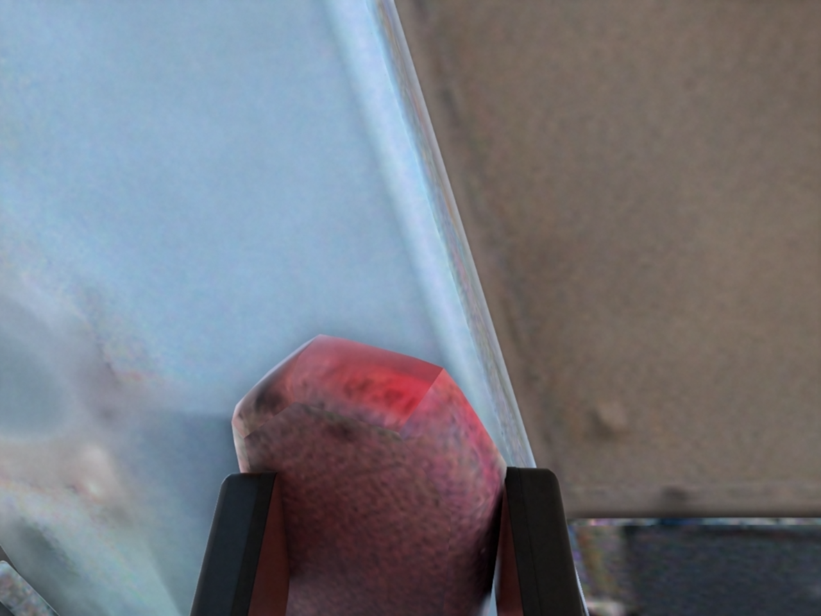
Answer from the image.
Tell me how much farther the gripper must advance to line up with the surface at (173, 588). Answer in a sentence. To be level with the surface at (173, 588), the gripper must still advance 27 millimeters.
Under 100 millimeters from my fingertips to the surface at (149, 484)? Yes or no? yes
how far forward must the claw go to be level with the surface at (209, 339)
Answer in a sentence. To be level with the surface at (209, 339), the gripper must still advance 23 millimeters.
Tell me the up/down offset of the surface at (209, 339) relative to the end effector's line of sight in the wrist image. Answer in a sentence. The gripper's vertical error to the surface at (209, 339), expressed in its own frame, is 14 millimeters up.
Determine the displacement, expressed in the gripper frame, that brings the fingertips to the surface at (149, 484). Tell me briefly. You'd move 43 millimeters left, 19 millimeters down and 28 millimeters forward.
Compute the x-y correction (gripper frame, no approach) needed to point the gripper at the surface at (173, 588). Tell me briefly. Move the gripper 43 millimeters left and 46 millimeters down.
